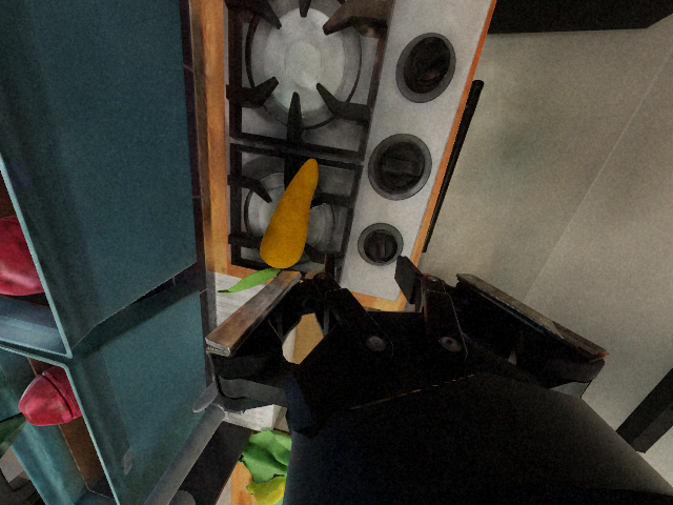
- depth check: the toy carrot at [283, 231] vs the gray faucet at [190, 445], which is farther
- the gray faucet
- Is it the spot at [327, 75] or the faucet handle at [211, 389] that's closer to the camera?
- the spot at [327, 75]
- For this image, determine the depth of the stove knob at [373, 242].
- ~21.4 centimeters
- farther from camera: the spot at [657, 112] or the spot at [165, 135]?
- the spot at [657, 112]
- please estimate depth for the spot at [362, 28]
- ~16.4 centimeters
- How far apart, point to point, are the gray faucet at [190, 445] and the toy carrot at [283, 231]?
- ~26.3 centimeters
